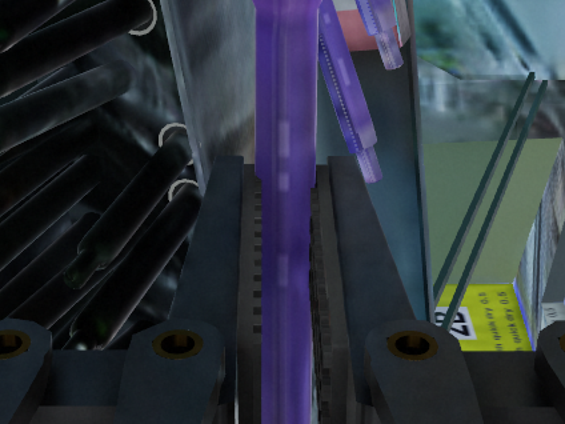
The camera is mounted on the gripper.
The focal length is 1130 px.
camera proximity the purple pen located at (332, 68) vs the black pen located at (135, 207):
The black pen.
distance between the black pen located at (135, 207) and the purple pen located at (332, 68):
9.0 cm.
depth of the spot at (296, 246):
18.8 cm.
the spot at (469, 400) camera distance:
12.4 cm.
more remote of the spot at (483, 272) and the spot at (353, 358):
The spot at (483, 272).
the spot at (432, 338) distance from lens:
13.5 cm.
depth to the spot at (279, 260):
18.9 cm.
